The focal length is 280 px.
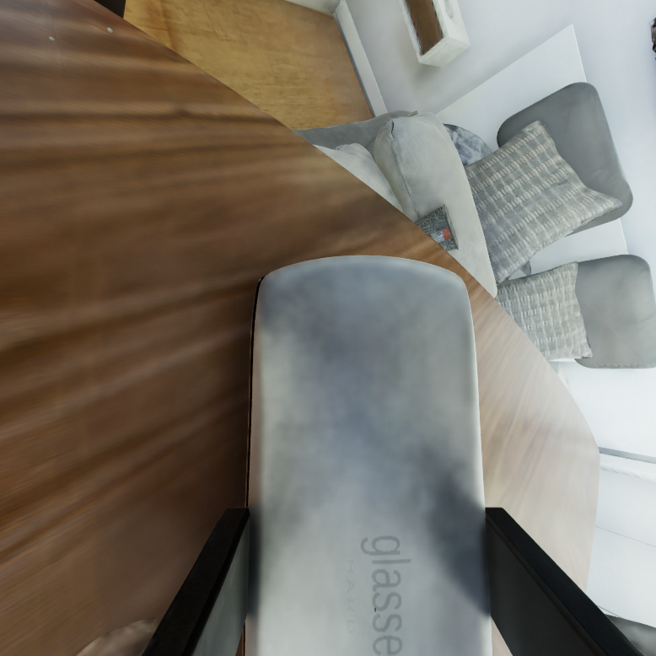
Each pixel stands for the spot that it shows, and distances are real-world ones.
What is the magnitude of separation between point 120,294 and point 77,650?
0.276 ft

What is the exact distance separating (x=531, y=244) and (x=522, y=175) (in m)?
0.282

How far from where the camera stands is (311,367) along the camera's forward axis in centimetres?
7.1

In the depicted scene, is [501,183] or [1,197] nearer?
[1,197]

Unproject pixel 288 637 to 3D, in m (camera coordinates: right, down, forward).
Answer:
(-0.008, 0.065, 0.070)

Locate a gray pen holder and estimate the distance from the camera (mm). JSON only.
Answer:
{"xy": [444, 207], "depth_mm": 640}

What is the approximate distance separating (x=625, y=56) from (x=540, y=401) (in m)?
1.745

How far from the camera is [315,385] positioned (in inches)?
2.77

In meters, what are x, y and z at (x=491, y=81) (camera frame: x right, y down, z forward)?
(0.833, -1.276, 1.294)

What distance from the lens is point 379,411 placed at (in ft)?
0.227

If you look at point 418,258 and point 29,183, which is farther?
point 418,258

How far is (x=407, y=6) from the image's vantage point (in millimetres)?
1138

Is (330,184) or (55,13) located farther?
(330,184)

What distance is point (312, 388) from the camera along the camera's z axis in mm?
70

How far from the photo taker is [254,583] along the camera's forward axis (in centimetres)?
7.2

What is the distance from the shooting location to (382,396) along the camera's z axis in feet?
0.228

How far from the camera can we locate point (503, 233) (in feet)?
3.738

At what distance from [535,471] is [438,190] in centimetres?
60.8
